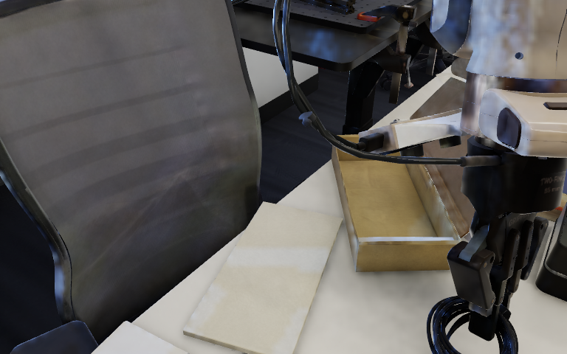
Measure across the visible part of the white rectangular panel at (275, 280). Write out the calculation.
True size ≈ 11.7 cm
Edge pixels: (225, 262), (315, 295)
Size in the image = √((315 - 225)² + (295 - 262)²) = 96 px
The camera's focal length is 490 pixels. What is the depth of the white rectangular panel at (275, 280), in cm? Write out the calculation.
Depth = focal length × true size / size in the image = 490 × 11.7 / 96 = 59.7 cm
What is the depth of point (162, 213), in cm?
84.2
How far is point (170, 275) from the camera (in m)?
0.907
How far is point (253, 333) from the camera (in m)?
0.510
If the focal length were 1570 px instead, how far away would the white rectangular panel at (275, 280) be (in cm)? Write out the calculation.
Depth = focal length × true size / size in the image = 1570 × 11.7 / 96 = 191.3 cm
